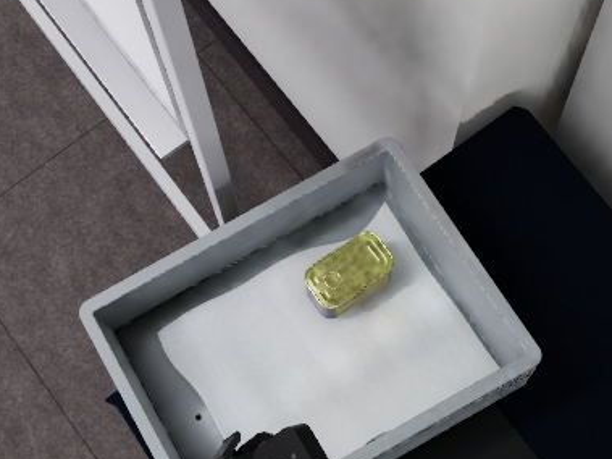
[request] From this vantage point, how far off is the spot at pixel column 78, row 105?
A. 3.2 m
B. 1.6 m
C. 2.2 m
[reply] C
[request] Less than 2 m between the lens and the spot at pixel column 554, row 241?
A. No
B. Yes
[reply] B
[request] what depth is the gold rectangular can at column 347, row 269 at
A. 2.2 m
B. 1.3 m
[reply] B
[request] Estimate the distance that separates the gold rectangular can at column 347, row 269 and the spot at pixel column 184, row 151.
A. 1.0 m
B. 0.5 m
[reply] A
